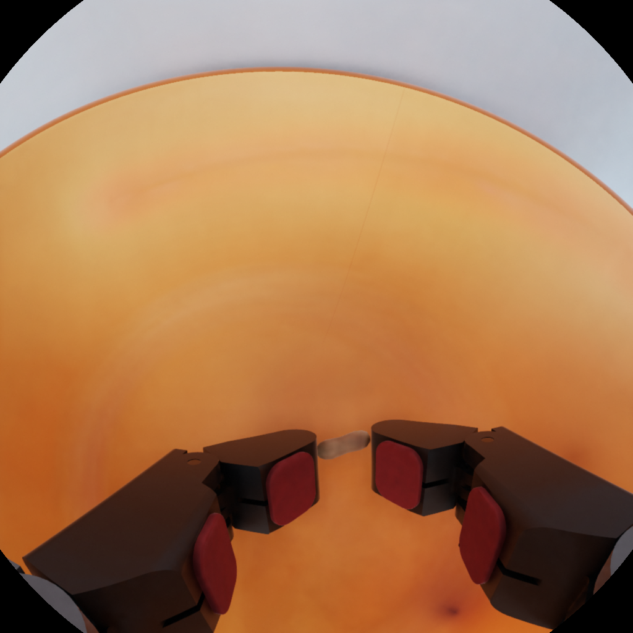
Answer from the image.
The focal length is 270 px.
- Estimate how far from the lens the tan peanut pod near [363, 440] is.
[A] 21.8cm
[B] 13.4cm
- B
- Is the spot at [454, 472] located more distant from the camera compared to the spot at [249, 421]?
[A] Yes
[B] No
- B
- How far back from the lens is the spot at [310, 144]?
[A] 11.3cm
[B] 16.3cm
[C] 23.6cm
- B
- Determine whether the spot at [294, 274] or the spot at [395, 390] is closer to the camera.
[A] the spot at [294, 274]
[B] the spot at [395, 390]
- B
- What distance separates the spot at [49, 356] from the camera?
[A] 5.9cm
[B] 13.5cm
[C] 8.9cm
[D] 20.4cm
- B
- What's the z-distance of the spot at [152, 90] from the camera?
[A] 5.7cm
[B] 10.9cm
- B
